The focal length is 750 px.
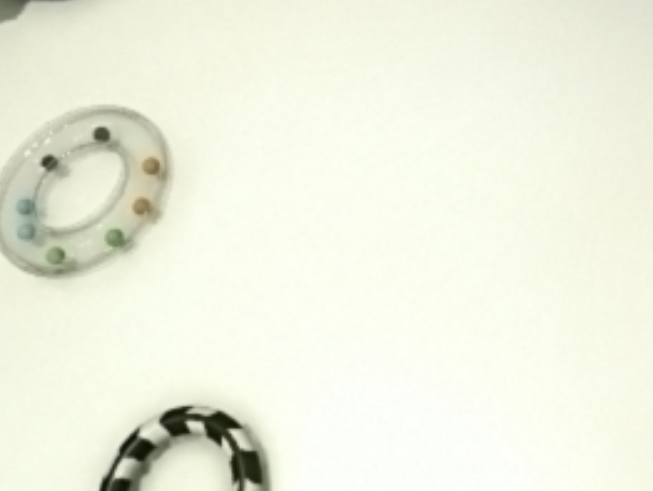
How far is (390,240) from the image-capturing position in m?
0.29

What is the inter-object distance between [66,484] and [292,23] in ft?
0.73

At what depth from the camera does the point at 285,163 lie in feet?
1.07

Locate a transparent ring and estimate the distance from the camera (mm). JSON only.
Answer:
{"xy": [95, 133], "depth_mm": 343}

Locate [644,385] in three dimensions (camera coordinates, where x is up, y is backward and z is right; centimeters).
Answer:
(-4.5, -23.7, 10.3)

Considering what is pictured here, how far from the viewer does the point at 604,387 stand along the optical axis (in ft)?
0.79

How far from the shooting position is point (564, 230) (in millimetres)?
269

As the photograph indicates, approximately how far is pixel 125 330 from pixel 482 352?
0.14 meters

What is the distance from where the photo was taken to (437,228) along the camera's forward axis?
28.7 centimetres

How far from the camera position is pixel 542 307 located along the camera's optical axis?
259 millimetres

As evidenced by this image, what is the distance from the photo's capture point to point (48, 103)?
394 mm

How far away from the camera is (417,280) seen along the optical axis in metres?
0.28

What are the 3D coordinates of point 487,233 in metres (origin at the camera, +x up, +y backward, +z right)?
(0.005, -0.279, 0.061)

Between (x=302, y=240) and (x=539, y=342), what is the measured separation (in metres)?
0.10
